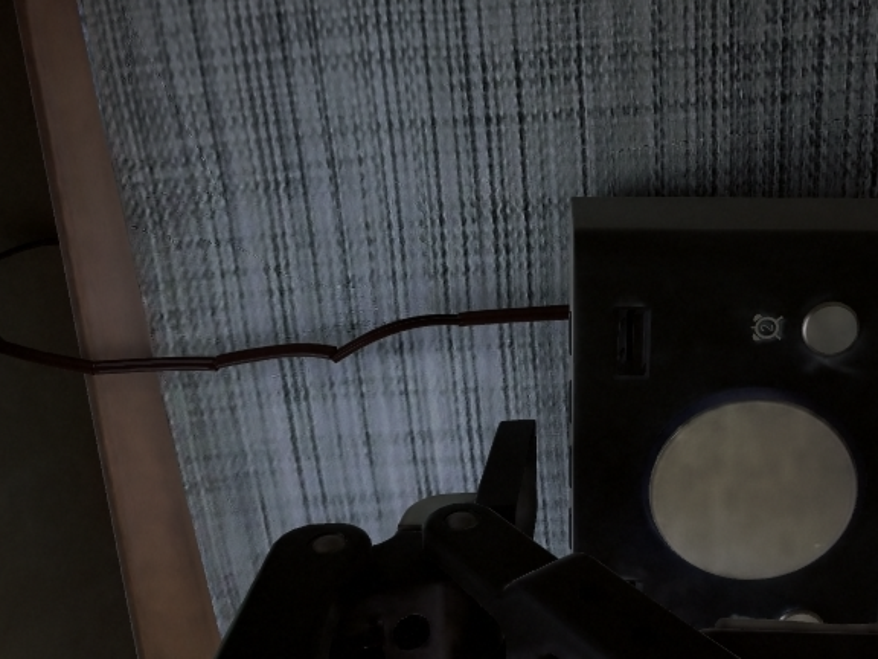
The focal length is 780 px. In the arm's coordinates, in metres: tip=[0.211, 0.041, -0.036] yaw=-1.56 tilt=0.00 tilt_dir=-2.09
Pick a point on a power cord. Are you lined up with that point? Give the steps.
Power cord: at (118, 365)
Spot straight below the gripper: (708, 371)
Gap right in the image ~ -0.168 m
Gap up in the image ~ 0.000 m
Image right, in the arm's axes = (cos(yaw), sin(yaw)) = (cos(-1.56), sin(-1.56)) = (0.011, -1.000)
Image up, in the arm's axes = (-sin(yaw), cos(yaw)) = (1.000, 0.011)
Move = gap right * image right + gap up * image up = -0.168 * (0.011, -1.000) + 0.000 * (1.000, 0.011) = (-0.002, 0.168) m
Target = tip + move = (0.211, 0.041) + (-0.002, 0.168) = (0.209, 0.209) m
Distance to move = sqrt((-0.002)**2 + 0.168**2) = 0.168 m
Lined up (within 0.02 m)? 0.168 >= 0.02, so no
